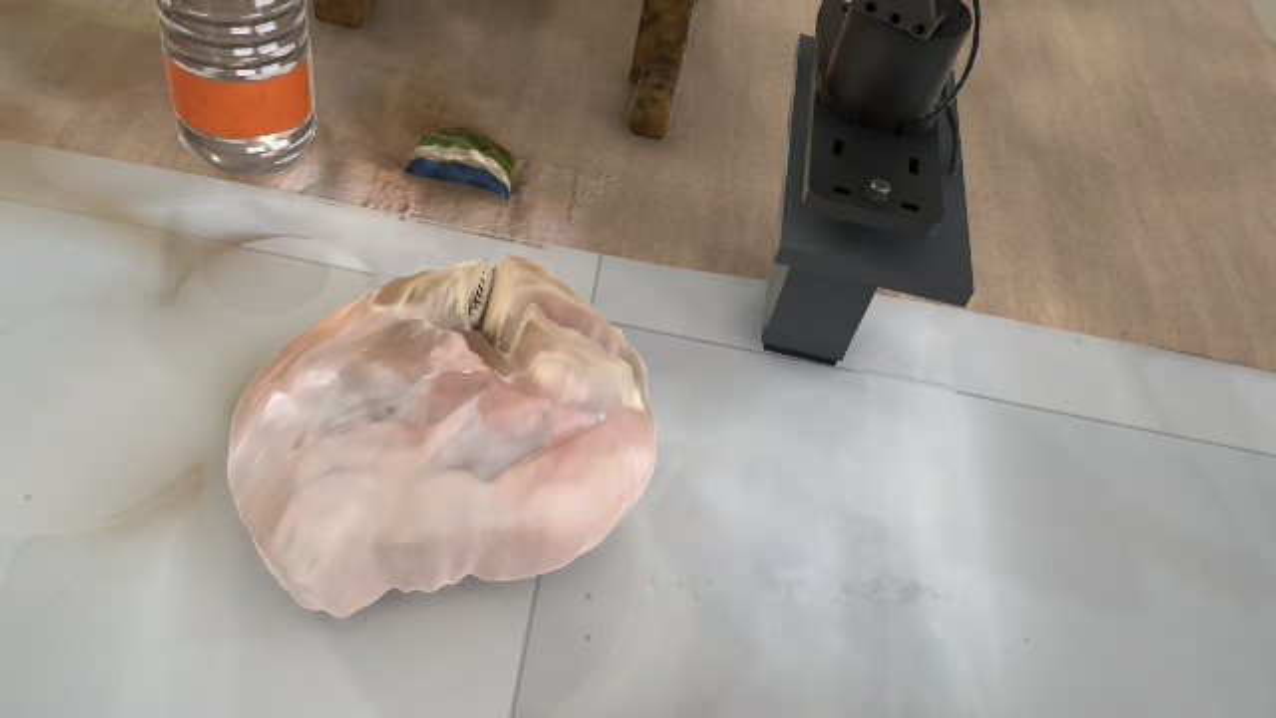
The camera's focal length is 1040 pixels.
The pink plastic bag @ (383, 491) is at a depth of 18.1 in.
Looking through the camera, the wooden work stand @ (664, 60) is about 33.7 in away.
Edge to edge, the pink plastic bag @ (383, 491) spans about 8.1 in.
The distance between the lens and the clear jar @ (222, 102) is 26.7 in.
